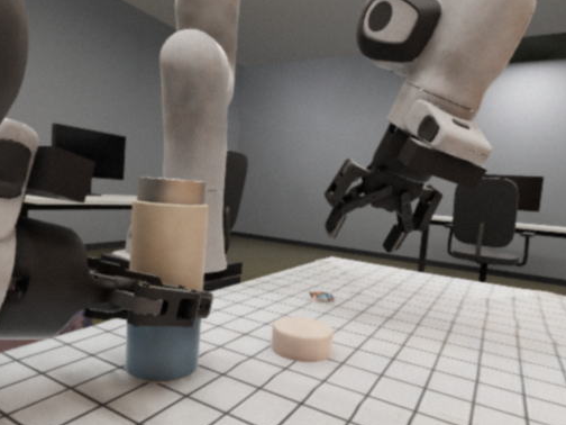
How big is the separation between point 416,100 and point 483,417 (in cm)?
31.3

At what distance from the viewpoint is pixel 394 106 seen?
0.482 m

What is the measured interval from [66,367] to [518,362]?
17.83 inches

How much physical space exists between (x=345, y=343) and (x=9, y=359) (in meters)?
0.329

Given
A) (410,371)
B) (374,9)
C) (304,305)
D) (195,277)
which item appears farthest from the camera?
(304,305)

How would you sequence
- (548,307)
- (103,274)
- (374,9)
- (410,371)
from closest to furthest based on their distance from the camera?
(103,274) < (410,371) < (374,9) < (548,307)

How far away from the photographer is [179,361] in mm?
325

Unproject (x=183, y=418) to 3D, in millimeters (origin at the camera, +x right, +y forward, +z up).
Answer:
(-70, 275, -145)

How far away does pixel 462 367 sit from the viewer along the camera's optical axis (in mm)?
416

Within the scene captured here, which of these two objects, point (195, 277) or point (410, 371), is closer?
point (195, 277)

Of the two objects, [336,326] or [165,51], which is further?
[165,51]

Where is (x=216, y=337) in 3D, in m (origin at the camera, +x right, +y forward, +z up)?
(-0.073, 0.430, -0.136)

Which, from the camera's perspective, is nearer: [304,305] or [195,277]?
[195,277]

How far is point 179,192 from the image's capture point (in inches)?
12.46

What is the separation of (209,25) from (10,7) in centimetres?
62.5

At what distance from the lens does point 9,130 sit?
0.671ft

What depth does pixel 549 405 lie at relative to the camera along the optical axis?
35.1cm

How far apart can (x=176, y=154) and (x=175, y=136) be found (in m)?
0.029

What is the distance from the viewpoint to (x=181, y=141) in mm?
659

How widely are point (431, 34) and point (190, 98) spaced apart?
349 mm

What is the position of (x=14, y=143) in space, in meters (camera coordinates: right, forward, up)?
(-0.142, 0.206, 0.036)

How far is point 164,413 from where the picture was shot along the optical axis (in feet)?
0.918

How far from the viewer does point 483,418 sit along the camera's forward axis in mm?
318
